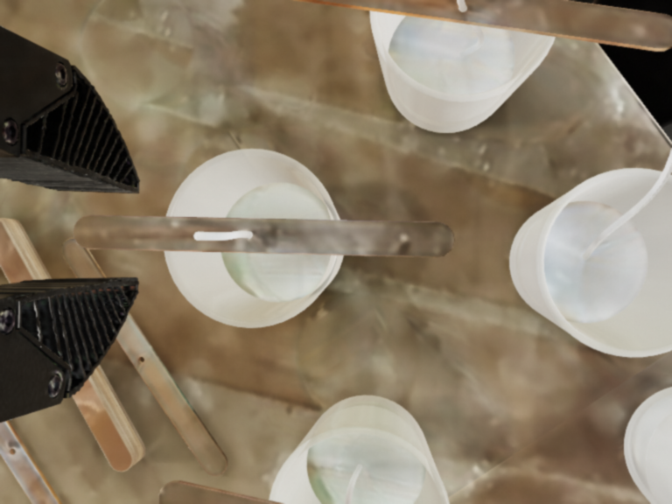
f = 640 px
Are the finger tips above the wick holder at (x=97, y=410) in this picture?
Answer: Yes
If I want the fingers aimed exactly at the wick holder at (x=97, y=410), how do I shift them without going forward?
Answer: Left: 32mm; down: 70mm
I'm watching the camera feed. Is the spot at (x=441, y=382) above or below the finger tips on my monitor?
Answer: Below
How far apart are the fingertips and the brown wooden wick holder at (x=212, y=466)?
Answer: About 123mm
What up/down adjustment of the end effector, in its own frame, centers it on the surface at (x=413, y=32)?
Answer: Up: 80mm
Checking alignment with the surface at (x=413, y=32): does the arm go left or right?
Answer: Right
